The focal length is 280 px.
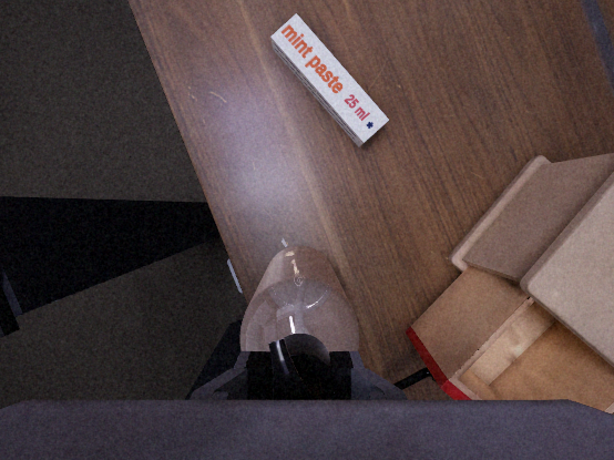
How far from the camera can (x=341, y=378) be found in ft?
0.42

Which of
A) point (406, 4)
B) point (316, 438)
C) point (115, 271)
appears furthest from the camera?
point (115, 271)

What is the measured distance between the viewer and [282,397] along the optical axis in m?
0.10

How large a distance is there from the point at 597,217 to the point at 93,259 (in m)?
0.59

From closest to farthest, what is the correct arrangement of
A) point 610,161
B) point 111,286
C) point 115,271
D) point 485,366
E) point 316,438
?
point 316,438 → point 610,161 → point 485,366 → point 115,271 → point 111,286

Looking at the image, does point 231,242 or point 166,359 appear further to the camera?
point 166,359

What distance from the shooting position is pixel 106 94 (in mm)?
1113

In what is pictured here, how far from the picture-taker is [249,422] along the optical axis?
8.5 cm

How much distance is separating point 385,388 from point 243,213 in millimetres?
230

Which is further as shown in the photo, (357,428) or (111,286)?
(111,286)

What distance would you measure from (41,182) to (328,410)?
155.4 cm

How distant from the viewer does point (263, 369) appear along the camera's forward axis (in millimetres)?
128

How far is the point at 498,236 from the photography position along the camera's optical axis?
279 mm

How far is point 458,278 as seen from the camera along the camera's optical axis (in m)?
0.30

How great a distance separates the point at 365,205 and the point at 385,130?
0.09 metres

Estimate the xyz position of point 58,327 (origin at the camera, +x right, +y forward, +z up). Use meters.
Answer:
(-1.054, 1.201, -0.405)

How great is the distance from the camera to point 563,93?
29.9 centimetres

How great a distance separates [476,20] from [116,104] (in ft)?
4.30

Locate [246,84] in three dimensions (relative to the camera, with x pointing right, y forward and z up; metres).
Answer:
(-0.065, 0.291, 0.158)

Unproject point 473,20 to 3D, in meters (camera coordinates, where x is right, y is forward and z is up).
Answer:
(0.180, 0.290, 0.228)

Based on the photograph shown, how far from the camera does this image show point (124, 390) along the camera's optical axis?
48.55 inches

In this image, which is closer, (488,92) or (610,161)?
(610,161)

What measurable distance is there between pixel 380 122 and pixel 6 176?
158.7 centimetres
